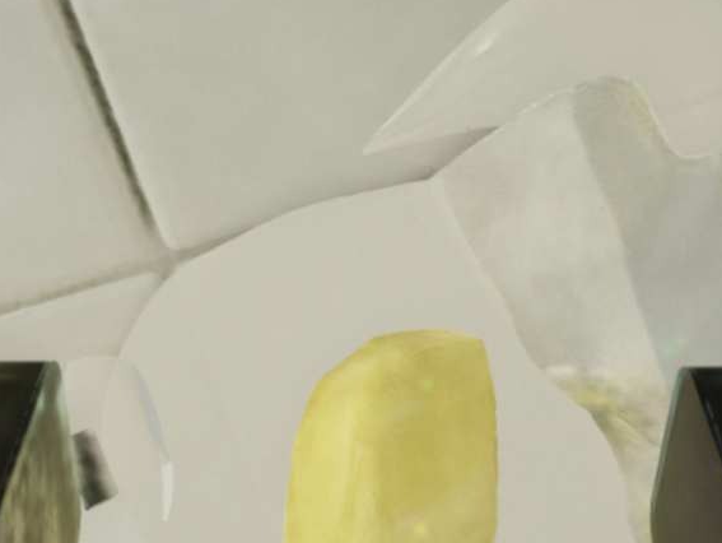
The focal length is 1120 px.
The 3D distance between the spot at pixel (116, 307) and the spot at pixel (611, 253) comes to 8.2 cm.
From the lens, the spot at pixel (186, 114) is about 16.5 cm away.
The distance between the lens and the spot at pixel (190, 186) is 17.3 cm.
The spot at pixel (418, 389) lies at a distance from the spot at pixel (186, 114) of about 5.9 cm.
